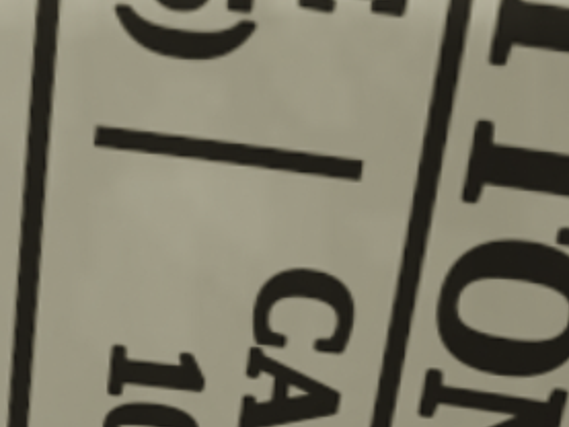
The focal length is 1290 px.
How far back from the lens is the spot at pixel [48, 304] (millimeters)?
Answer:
That's 60mm.
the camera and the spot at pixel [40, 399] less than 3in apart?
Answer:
Yes
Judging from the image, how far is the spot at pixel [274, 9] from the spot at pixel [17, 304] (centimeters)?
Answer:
It's about 1.8cm.
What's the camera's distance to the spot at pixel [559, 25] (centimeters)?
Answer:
That's 5.5cm.
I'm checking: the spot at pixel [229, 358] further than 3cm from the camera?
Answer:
Yes
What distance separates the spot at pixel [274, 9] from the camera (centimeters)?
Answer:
Estimated at 5.6cm.
